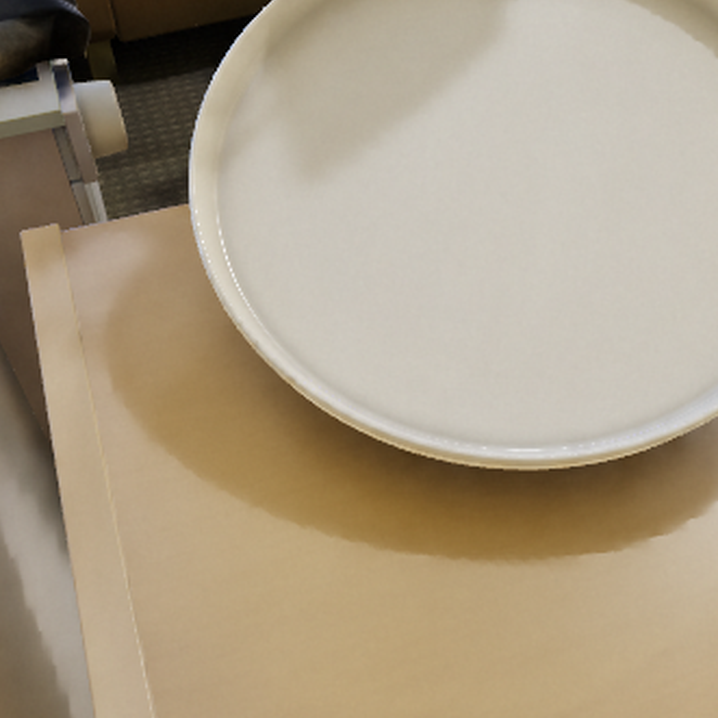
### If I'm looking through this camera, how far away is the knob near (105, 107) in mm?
774 mm

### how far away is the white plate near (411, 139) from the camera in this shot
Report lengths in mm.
391 mm

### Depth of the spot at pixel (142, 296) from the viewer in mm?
416 mm

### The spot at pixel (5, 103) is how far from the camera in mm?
747 mm

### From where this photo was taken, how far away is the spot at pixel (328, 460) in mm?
353 mm

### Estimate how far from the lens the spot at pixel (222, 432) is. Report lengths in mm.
364 mm

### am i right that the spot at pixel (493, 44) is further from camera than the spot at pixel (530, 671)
yep

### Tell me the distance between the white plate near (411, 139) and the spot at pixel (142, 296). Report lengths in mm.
139 mm

